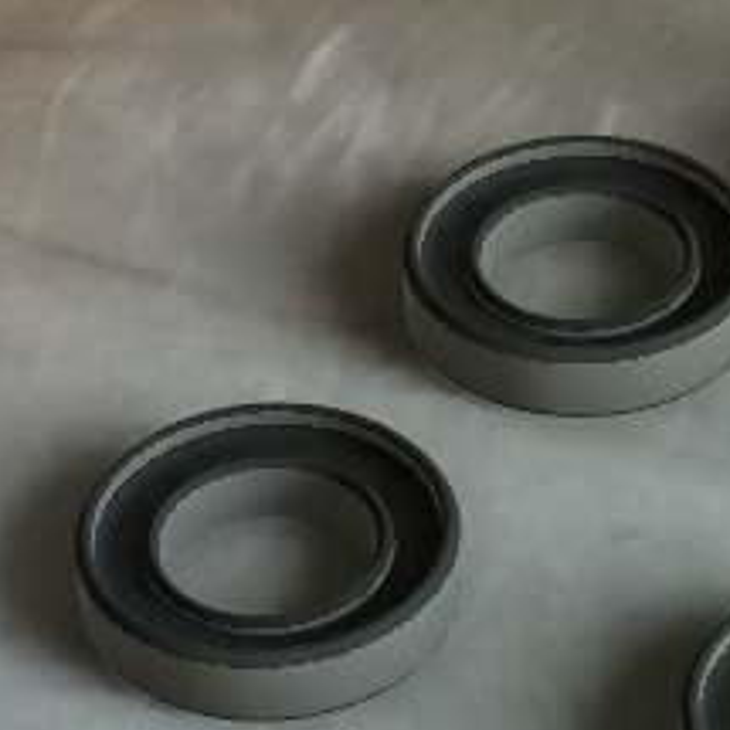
depth of point (707, 208): 86.2 centimetres
point (334, 684) distance from lens: 76.3 centimetres
sensor-to-point (456, 348) distance: 83.1 centimetres
distance from point (707, 208) to point (426, 582): 13.2 centimetres
